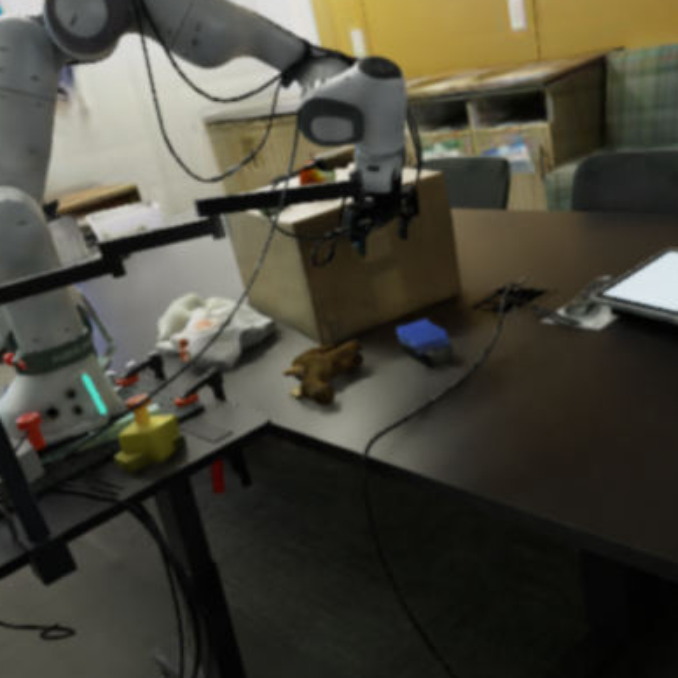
* **sensor-to-stop button box at pixel (x=144, y=449) distance:** 4.3 feet.
* **camera depth of pixel (x=659, y=177):** 7.3 feet.
* **pixel (x=608, y=245) distance from viewpoint:** 6.6 feet.
* **point-to-point distance pixel (x=28, y=48)–the brown plush toy at pixel (x=315, y=360):** 2.2 feet.
